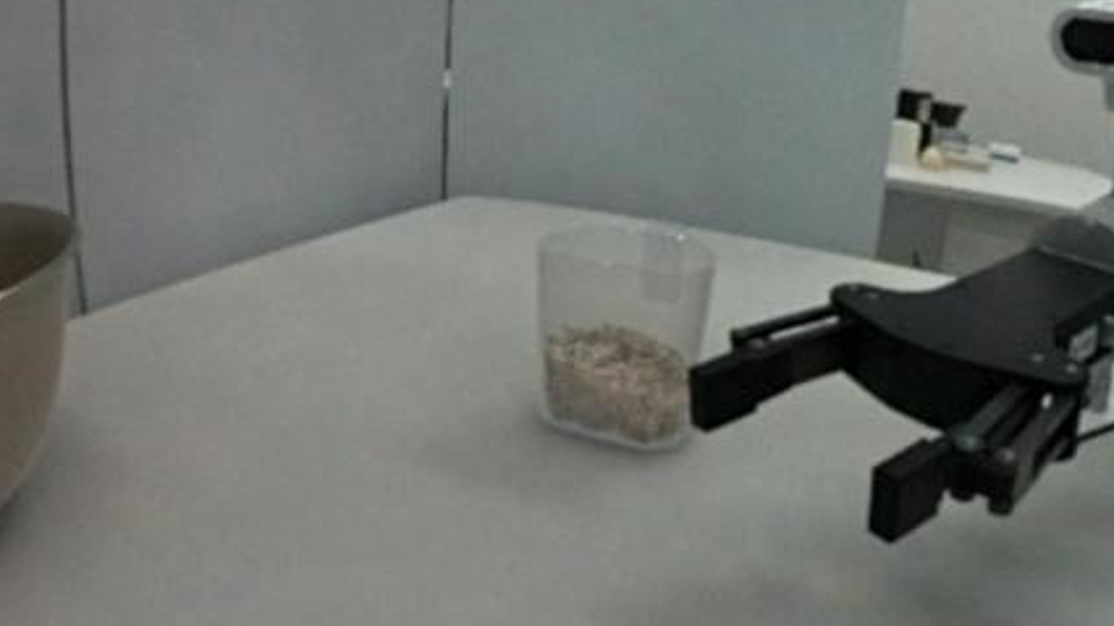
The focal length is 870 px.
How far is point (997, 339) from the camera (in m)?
0.223
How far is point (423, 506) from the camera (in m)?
0.294
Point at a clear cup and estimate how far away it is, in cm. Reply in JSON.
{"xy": [591, 354], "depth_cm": 33.4}
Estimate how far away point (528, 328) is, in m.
0.466
